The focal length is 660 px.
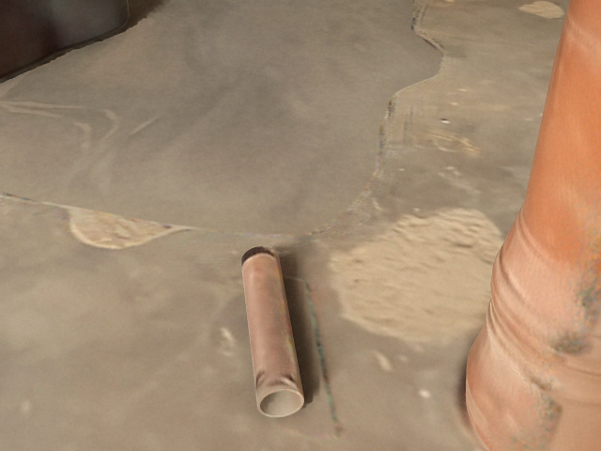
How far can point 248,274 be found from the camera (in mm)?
377

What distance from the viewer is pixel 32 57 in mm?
579

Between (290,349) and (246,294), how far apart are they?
49 millimetres

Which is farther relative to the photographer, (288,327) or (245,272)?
(245,272)

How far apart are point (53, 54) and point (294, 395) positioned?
426 millimetres

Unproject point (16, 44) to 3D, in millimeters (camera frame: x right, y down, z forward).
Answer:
(-241, -153, 559)

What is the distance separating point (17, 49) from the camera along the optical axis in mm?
562

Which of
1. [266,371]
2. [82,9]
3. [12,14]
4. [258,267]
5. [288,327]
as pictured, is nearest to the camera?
[266,371]

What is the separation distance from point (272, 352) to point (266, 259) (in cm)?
6.8

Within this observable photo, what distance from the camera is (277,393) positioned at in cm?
33.7

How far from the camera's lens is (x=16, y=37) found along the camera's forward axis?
1.825 feet

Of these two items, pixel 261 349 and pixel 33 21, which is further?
pixel 33 21

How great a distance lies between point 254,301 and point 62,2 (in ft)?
1.23

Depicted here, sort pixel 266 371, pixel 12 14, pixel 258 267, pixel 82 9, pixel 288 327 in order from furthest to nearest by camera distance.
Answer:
pixel 82 9
pixel 12 14
pixel 258 267
pixel 288 327
pixel 266 371

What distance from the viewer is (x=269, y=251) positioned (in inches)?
15.31

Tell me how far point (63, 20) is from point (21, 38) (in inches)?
1.88

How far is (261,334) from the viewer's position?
34.0cm

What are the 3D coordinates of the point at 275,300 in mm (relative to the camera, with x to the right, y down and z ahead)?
(-14, 41, 358)

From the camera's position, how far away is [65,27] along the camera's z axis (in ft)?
1.96

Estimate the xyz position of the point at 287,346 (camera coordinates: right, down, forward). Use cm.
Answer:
(-0.6, 6.1, 33.6)

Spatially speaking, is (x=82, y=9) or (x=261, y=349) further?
(x=82, y=9)

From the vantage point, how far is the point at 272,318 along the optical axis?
1.139 ft

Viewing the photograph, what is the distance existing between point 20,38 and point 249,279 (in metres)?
0.34
